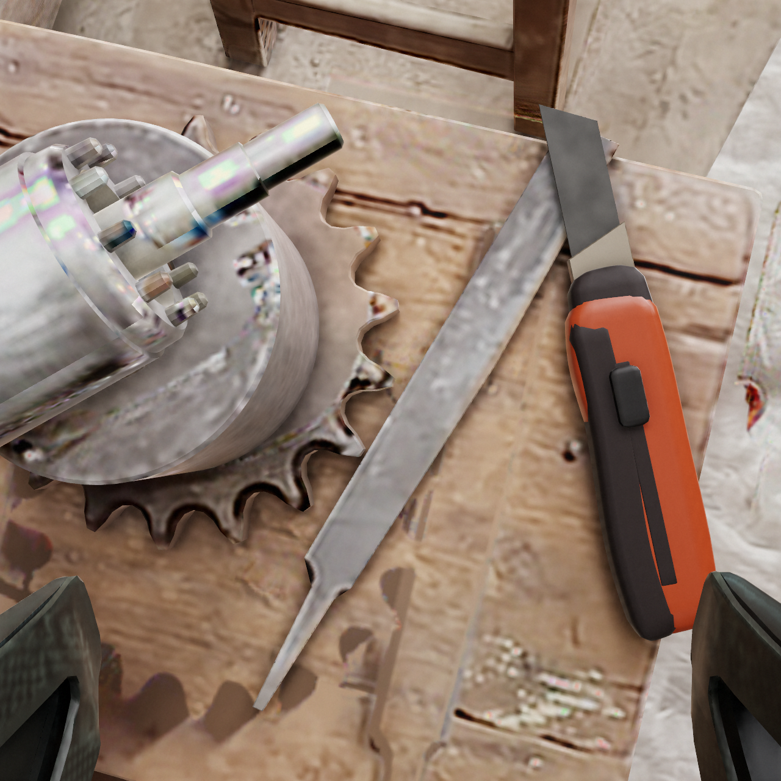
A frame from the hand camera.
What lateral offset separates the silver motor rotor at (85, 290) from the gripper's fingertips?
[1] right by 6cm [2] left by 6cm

[2] left by 6cm

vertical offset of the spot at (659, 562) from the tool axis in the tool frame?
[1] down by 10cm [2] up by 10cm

[1] down by 10cm

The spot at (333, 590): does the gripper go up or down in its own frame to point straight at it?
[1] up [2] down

[2] down

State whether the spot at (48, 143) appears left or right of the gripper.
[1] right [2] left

[2] left

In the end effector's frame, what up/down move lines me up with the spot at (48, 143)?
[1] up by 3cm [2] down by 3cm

[1] up by 3cm

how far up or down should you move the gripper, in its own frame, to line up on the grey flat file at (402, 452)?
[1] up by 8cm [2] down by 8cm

[2] down by 8cm

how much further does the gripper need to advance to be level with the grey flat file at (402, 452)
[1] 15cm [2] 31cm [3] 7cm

[1] 15cm

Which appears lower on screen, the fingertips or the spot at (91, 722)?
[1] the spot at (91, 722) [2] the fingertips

[1] the spot at (91, 722)

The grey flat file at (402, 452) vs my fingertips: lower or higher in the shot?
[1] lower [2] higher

[2] higher

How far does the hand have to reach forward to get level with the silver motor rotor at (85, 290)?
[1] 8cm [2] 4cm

[1] 8cm

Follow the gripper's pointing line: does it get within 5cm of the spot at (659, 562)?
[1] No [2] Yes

[1] No

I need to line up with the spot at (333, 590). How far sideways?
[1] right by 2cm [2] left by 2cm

[2] left by 2cm

